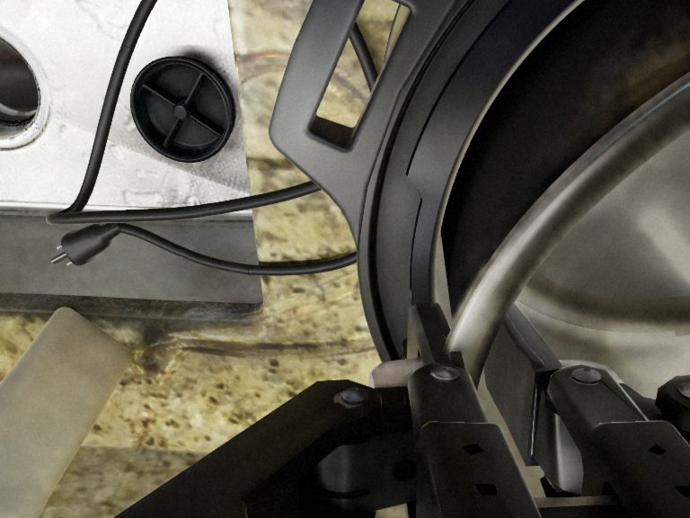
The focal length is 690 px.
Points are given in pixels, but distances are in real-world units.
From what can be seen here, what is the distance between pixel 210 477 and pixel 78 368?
1.279 feet

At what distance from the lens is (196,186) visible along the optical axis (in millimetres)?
588

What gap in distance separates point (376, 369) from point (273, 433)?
0.039m

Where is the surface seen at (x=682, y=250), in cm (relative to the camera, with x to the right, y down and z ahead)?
(13.8, -0.4, 28.3)

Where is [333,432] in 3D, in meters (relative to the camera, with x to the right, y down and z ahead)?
(-0.002, 0.028, 0.110)

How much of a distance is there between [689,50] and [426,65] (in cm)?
6.3

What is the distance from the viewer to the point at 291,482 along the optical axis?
0.337 ft

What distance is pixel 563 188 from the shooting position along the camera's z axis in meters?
0.118

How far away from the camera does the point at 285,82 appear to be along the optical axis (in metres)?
0.177

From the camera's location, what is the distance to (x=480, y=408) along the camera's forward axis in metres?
0.115

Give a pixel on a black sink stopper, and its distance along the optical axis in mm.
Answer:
(195, 102), 539 mm

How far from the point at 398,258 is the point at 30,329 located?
0.379m

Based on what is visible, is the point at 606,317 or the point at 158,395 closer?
the point at 606,317

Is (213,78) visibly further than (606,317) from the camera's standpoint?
Yes

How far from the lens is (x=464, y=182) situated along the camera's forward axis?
0.187 m

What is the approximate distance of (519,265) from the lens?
5.01 inches

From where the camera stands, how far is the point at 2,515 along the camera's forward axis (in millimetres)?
365

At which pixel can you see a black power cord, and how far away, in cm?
[77, 250], 45.0 cm
